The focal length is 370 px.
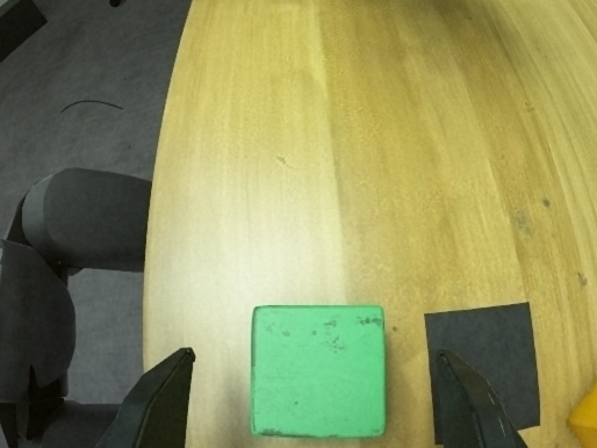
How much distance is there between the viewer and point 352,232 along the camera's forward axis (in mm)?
157

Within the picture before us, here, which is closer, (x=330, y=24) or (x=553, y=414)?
(x=553, y=414)

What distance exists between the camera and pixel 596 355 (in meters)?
0.122

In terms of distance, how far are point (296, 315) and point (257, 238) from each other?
0.061 m

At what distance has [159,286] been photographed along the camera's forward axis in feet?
0.514

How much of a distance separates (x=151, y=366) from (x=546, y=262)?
0.610 ft

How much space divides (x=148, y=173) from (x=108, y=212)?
0.892m

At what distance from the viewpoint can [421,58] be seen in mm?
193

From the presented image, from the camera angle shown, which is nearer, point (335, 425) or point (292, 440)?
point (335, 425)

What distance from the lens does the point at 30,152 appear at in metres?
1.262

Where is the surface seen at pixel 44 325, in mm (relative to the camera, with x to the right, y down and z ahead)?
(-209, 76, 241)

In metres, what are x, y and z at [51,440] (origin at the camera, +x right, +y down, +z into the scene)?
(-0.204, 0.165, 0.211)

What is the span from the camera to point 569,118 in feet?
0.560

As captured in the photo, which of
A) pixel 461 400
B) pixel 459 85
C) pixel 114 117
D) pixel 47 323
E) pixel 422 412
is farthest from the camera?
pixel 114 117

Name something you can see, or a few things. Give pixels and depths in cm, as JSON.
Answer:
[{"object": "green block", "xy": [310, 346], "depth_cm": 10.2}]

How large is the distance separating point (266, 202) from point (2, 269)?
0.221m

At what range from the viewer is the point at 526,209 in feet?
0.501

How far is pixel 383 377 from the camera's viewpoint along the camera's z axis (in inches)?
3.81
